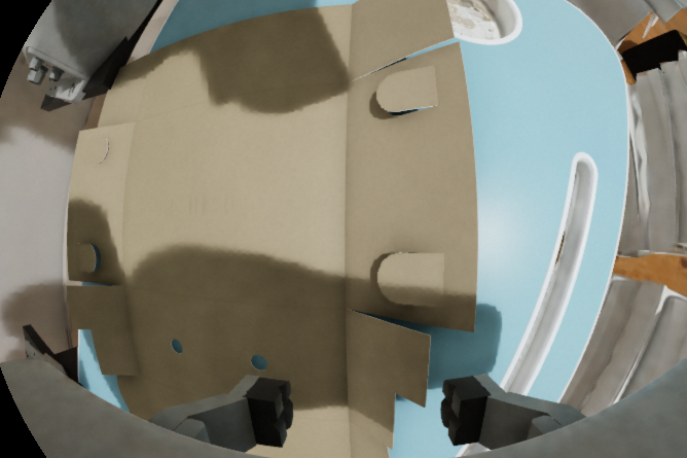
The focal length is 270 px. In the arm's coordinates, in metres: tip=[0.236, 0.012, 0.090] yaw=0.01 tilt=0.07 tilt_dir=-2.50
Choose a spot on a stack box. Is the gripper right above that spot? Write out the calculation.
Stack box: pixel (663, 219)
Going straight down, the gripper lands at: (369, 359)
Offset right in the picture: about 0.284 m
Offset up in the picture: about 0.070 m
Picture right, in the arm's axes = (cos(yaw), sin(yaw)) = (cos(0.01), sin(0.01)) = (1.000, 0.010)
Picture up, in the arm's axes = (-sin(yaw), cos(yaw)) = (-0.010, 1.000)
Move = offset right * picture right + offset up * picture up = 0.284 * (1.000, 0.010) + 0.070 * (-0.010, 1.000) = (0.283, 0.073) m
Goal = tip + move = (0.236, 0.012) + (0.283, 0.073) = (0.519, 0.085) m
Length of the move = sqrt(0.283^2 + 0.073^2) = 0.292 m
Lined up (within 0.02 m)? 0.292 >= 0.02, so no
